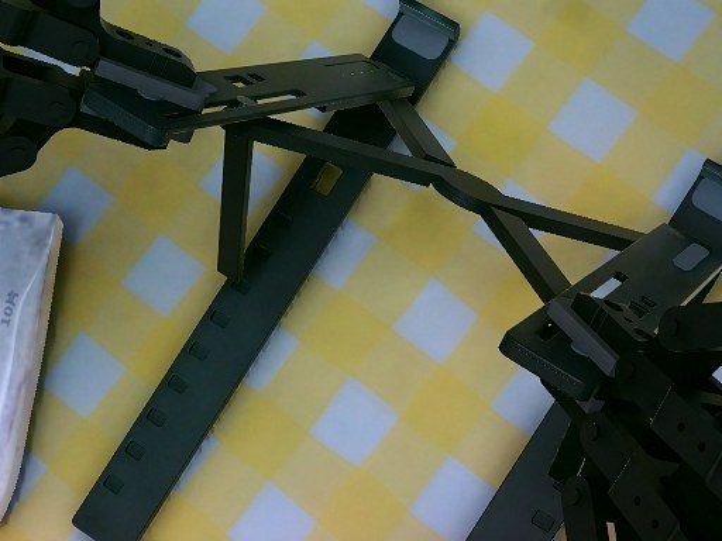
Kindly provide the distance between the spot at (660,419) and the black laptop stand at pixel (161,428). Round it.
=> Roughly 0.30 m
How far back from the lens is the black laptop stand at pixel (161,428)? Round it.
=> Roughly 0.65 m
The spot at (160,527) is how far from the camera? Round it.
=> Roughly 0.65 m
What is the distance between the camera and the spot at (347,368)? Round it.
=> Roughly 0.65 m
